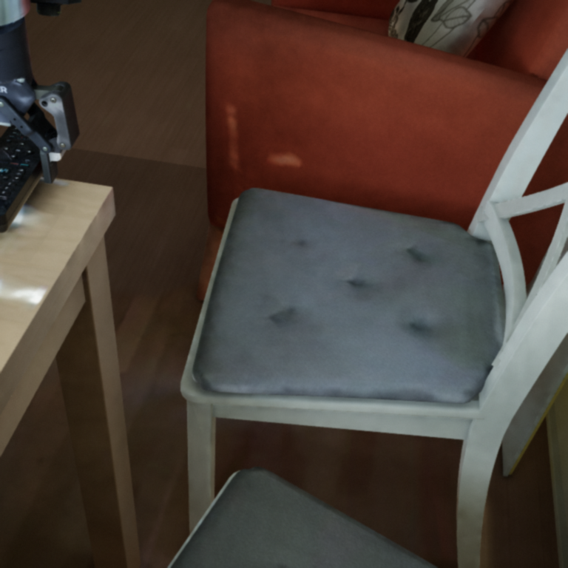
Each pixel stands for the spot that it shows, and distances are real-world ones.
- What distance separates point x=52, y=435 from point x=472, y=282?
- about 0.83m
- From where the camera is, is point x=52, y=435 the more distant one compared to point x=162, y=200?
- no
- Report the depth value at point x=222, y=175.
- about 1.53m
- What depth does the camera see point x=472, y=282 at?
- about 1.15m
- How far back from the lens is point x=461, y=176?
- about 1.40m
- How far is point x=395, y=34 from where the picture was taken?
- about 1.73m
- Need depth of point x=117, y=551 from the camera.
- about 1.20m
